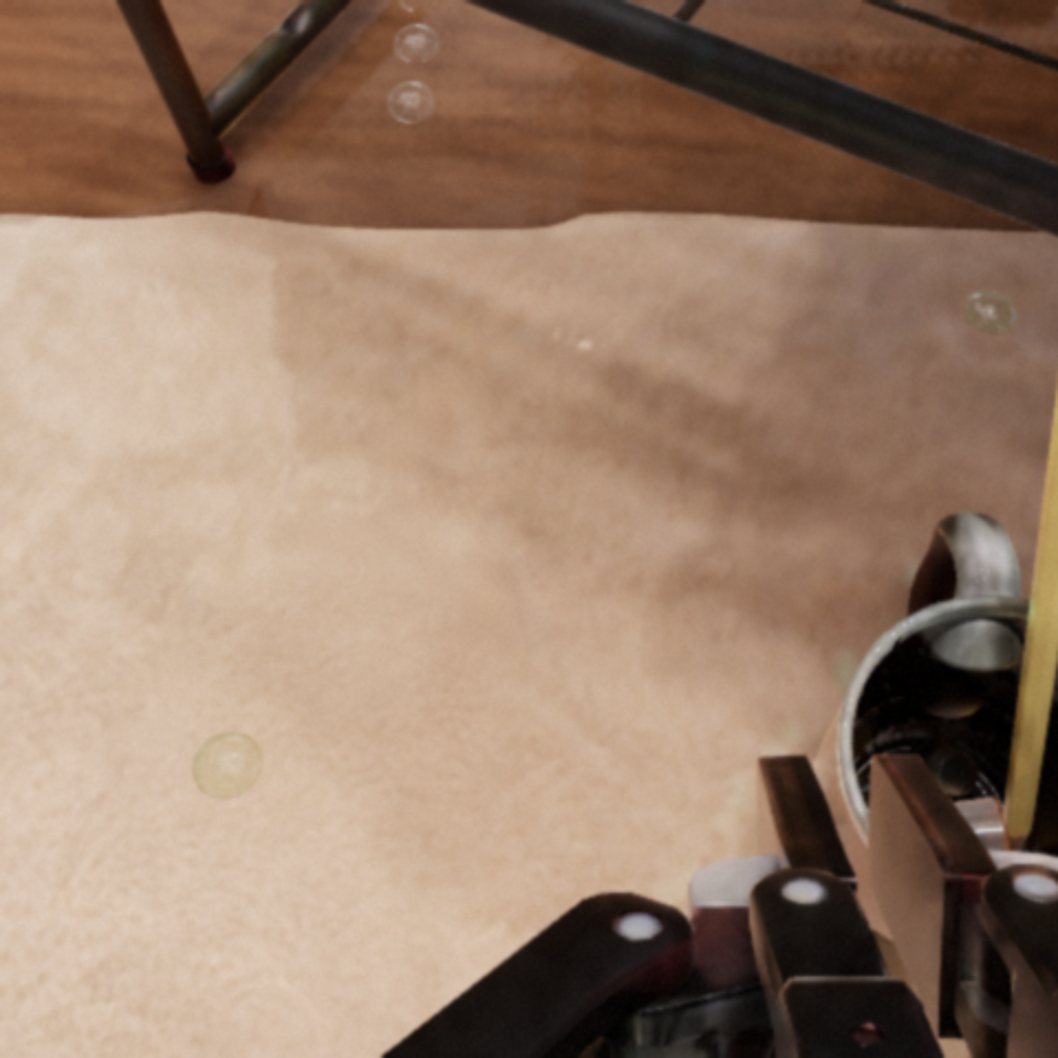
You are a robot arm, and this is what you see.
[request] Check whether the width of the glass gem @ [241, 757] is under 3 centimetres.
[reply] Yep
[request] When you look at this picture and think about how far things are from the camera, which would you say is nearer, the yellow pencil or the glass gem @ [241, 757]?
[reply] The yellow pencil
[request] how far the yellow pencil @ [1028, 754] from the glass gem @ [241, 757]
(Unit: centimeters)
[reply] Approximately 21.8 centimetres
